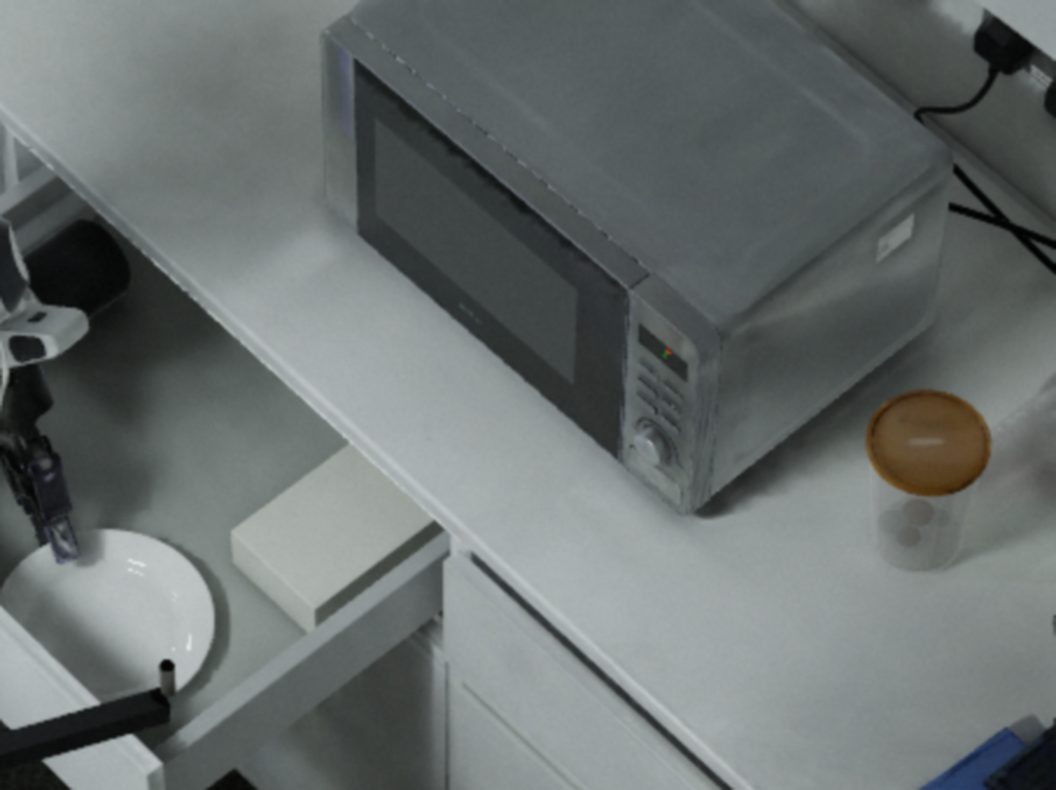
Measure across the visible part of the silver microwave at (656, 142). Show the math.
True span ≈ 36.6 cm
Opposite edges: (482, 342), (774, 7)
Span in the image = √((774 − 482)² + (342 − 7)²) = 444 px
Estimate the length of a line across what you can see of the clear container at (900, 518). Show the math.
True span ≈ 7.4 cm
Opposite edges: (872, 515), (964, 527)
Span in the image = √((964 − 872)² + (527 − 515)²) = 93 px
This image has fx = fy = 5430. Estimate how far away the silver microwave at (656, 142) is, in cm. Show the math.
Depth = focal length × true span / span in the image = 5430 × 36.6 / 444 = 447.6 cm
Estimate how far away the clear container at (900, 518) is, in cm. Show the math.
Depth = focal length × true span / span in the image = 5430 × 7.4 / 93 = 432.1 cm
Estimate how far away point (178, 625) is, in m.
4.59
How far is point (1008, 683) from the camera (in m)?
4.32
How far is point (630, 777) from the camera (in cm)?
443.2
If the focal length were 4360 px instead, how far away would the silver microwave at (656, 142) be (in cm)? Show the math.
Depth = focal length × true span / span in the image = 4360 × 36.6 / 444 = 359.4 cm
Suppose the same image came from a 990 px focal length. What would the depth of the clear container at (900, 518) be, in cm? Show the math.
Depth = focal length × true span / span in the image = 990 × 7.4 / 93 = 78.8 cm
